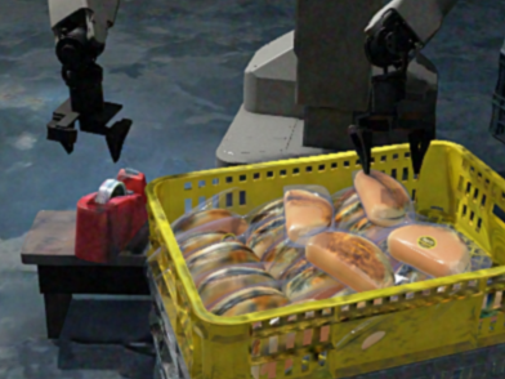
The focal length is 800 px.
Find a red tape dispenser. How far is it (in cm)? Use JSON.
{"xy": [108, 228], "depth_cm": 147.0}
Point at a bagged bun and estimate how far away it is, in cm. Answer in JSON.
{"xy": [372, 264], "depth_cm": 119.6}
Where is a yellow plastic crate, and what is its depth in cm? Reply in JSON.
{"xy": [231, 377], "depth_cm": 109.7}
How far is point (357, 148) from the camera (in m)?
1.36
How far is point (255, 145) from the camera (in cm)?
188.3
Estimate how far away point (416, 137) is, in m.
1.37
